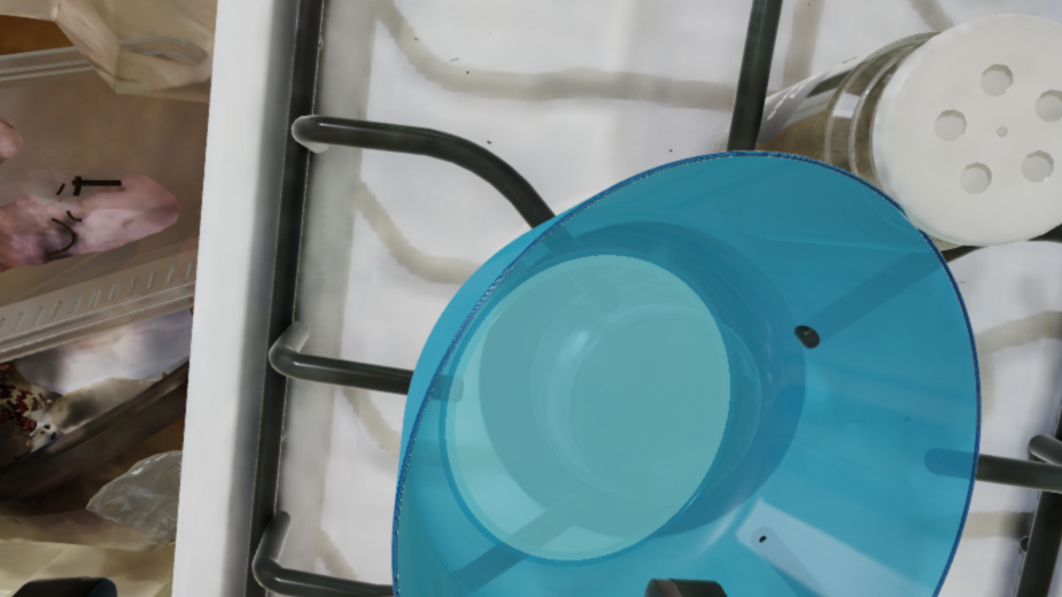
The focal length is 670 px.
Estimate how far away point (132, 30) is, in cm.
30.2
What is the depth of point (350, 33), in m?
0.197
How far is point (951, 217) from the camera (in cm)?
11.4
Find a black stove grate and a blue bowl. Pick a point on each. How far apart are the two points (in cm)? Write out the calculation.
Black stove grate: at (746, 118), depth ~ 15.2 cm
Blue bowl: at (694, 401), depth ~ 16.7 cm
Difference across the image ~ 6.7 cm
Depth difference = 16.7 - 15.2 = 1.5 cm
Distance = sqrt(difference across the image**2 + depth difference**2) = sqrt(6.7**2 + 1.5**2) = 6.9 cm
